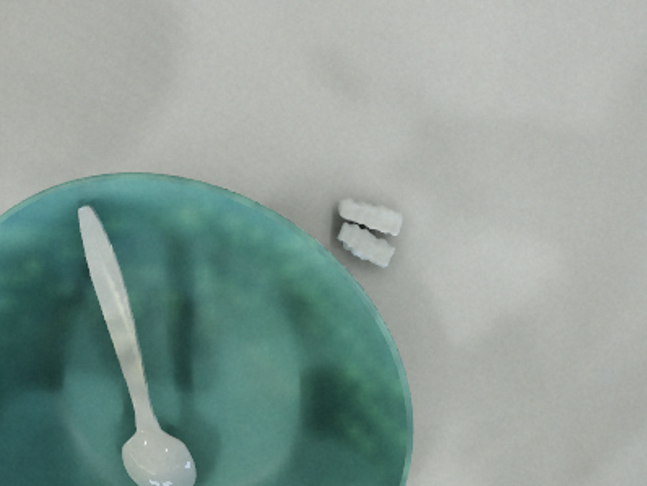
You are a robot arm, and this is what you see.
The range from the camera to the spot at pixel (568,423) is 21.5 cm.
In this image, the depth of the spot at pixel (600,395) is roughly 21.5 cm.
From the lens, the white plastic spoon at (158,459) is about 16.4 cm away.
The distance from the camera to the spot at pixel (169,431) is 19.2 cm.
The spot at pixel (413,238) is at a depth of 19.8 cm.
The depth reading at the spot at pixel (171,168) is 18.6 cm.
